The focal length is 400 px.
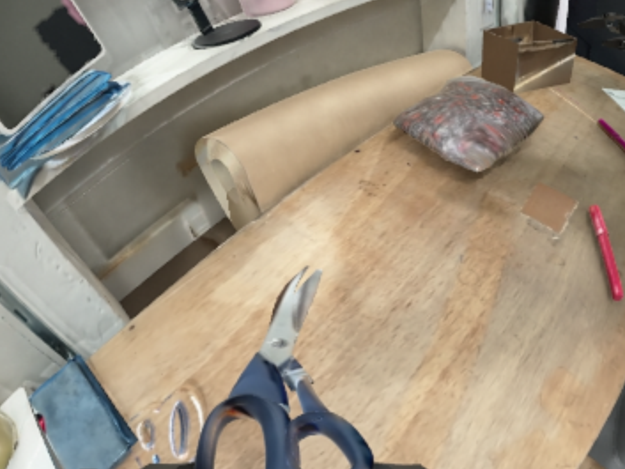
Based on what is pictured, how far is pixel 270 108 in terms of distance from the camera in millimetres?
540

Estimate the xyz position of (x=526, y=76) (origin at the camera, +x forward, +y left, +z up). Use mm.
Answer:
(627, -392, 306)

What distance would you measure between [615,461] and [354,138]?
1.019m

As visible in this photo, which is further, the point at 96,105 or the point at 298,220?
the point at 298,220

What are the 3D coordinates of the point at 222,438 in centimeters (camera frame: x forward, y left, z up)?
(31.5, 8.1, -18.1)

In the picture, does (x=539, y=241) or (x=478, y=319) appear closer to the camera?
(x=478, y=319)

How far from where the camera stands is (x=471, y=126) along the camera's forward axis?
0.501 m

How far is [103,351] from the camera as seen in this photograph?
40.3cm

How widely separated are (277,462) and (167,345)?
28.7cm

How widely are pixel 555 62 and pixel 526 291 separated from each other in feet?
1.744

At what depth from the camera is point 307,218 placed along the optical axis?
1.611 ft

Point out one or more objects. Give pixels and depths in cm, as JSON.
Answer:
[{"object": "black stand", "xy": [222, 38], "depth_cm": 42.7}, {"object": "standing mirror", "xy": [4, 9], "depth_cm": 26.0}, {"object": "blue-handled scissors", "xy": [250, 400], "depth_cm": 18.0}]

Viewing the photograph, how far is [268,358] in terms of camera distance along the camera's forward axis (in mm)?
212

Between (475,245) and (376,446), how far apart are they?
24.7 centimetres

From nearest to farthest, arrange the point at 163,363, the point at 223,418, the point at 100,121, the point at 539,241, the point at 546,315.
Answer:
the point at 223,418 → the point at 100,121 → the point at 546,315 → the point at 163,363 → the point at 539,241

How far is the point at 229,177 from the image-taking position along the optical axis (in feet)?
1.824

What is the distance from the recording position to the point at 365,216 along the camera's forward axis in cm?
47.7

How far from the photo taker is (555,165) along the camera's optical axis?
49.8cm
